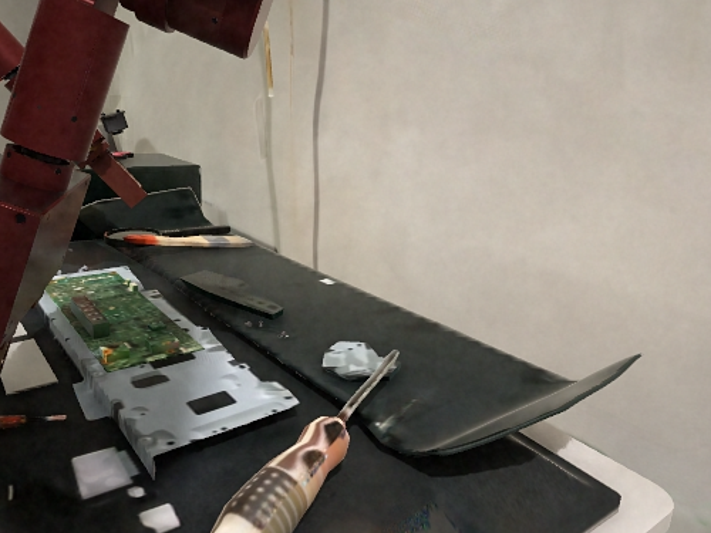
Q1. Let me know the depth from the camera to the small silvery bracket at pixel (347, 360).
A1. I'd estimate 47.1 centimeters.

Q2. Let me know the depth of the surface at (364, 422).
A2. I'd estimate 39.5 centimeters.

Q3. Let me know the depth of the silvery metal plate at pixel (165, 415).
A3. I'd estimate 38.1 centimeters.

